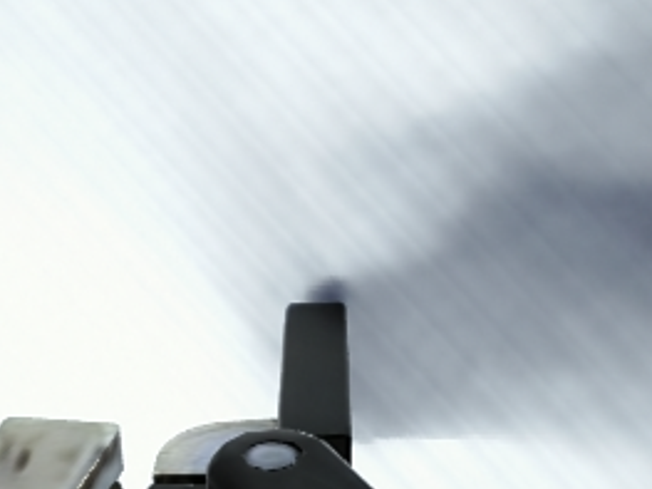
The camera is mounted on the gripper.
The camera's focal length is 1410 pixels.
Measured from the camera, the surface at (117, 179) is 17 centimetres away.
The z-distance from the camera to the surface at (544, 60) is 14 centimetres.
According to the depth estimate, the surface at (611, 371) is 15 centimetres from the camera.
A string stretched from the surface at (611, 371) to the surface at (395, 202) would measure 3 centimetres.
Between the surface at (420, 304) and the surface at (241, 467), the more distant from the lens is the surface at (420, 304).
